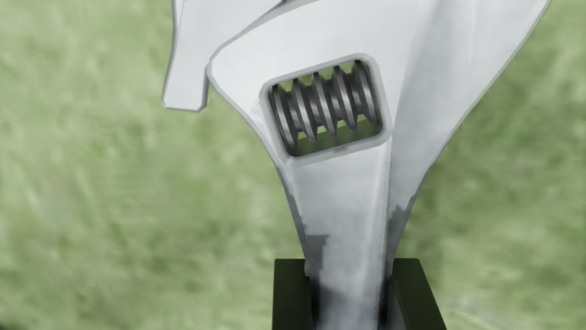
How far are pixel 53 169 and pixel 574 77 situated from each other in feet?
0.517

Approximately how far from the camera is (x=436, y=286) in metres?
0.161

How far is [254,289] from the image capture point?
177 millimetres

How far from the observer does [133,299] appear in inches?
7.47

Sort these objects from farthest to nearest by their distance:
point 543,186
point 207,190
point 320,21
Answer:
point 207,190 > point 543,186 > point 320,21

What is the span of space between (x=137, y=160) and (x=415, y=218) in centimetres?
8.7

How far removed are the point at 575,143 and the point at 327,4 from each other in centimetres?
8.5

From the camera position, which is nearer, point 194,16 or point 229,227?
point 194,16

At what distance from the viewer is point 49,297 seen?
19.8 cm

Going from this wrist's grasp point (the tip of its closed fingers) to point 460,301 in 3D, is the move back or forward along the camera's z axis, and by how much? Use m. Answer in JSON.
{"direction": "forward", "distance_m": 0.034}

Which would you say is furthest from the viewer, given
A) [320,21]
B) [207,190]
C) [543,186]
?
[207,190]

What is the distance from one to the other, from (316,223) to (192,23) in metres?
0.046

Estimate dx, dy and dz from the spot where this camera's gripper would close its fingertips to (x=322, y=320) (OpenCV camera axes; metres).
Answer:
(-0.006, 0.003, -0.009)

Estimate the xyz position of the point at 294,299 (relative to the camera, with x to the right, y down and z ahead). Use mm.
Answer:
(0, 28, 109)

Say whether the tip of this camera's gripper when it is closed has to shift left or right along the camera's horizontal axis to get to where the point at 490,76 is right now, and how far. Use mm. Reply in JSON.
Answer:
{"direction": "right", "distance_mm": 22}

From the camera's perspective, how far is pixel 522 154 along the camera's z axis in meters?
0.140

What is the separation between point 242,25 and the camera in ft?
0.297

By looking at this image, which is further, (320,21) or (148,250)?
(148,250)

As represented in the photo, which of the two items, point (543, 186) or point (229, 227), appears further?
point (229, 227)

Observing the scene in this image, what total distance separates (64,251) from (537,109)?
0.160 m

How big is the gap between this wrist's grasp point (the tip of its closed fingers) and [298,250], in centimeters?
4.1

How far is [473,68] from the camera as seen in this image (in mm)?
93

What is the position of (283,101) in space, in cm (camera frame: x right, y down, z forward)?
(-0.2, -1.2, 9.8)

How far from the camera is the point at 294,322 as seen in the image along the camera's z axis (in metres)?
0.102

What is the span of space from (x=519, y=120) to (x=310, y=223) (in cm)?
6.7

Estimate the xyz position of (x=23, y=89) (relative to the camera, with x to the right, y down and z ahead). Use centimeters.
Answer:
(-8.5, -2.4, 16.6)

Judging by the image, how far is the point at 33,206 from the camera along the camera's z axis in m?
0.183
